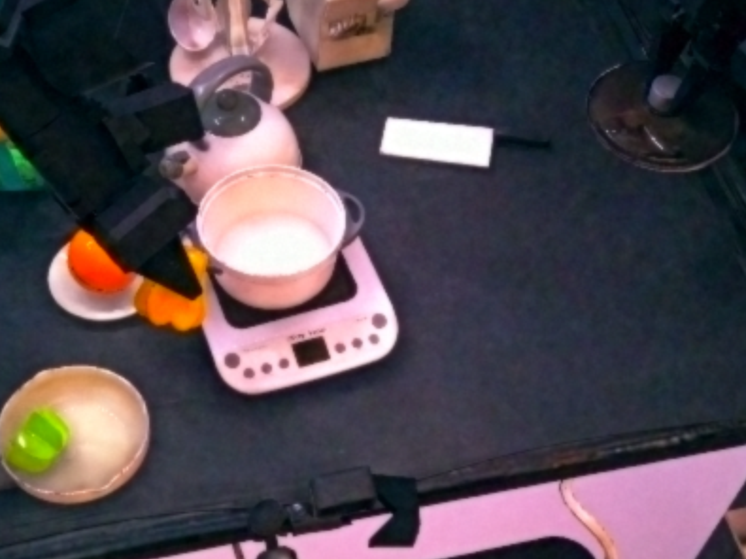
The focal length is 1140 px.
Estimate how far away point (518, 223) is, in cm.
103.9
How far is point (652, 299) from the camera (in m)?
0.997
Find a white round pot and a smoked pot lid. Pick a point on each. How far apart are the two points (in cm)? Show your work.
White round pot: at (250, 248), depth ~ 96.6 cm
Smoked pot lid: at (658, 135), depth ~ 86.2 cm
Difference in the image plane ~ 32.7 cm
Depth difference = 96.6 - 86.2 = 10.4 cm
Total distance = sqrt(difference in the image plane**2 + depth difference**2) = sqrt(32.7**2 + 10.4**2) = 34.3 cm
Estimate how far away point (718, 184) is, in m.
1.069
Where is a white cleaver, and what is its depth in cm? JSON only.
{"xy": [425, 133], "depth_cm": 108.9}
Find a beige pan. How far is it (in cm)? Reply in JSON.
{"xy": [116, 414], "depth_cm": 91.5}
